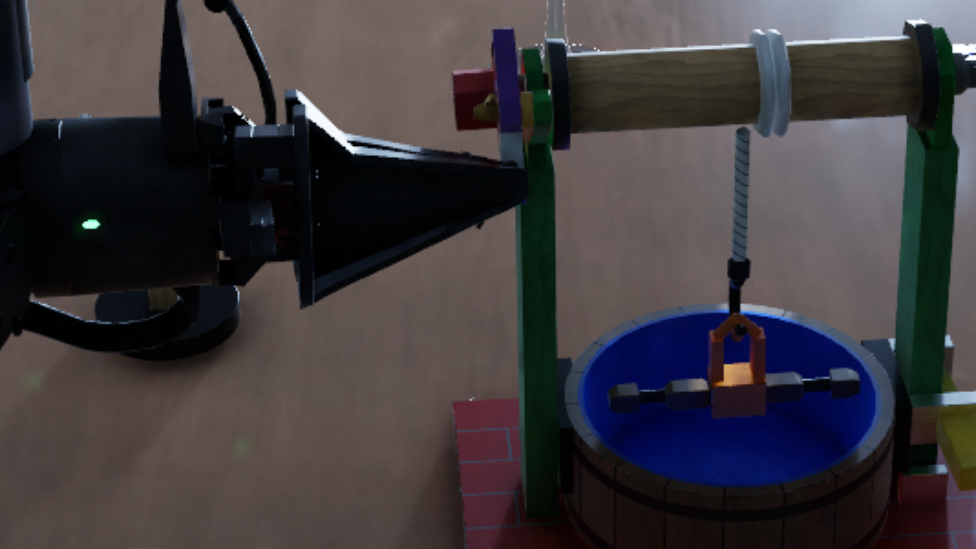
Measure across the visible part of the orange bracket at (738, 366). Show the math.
True size ≈ 2.1 cm
Opposite edges: (707, 366), (765, 366)
Size in pixels = 765 - 707 = 58 px
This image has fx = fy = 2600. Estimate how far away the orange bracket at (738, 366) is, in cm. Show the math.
Distance = focal length · true size / size in pixels = 2600 · 2.1 / 58 = 94.1 cm
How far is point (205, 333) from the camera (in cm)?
106.5
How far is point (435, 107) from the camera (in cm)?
124.9
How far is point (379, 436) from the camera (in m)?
1.02
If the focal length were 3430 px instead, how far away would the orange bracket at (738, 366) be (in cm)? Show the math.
Distance = focal length · true size / size in pixels = 3430 · 2.1 / 58 = 124.2 cm
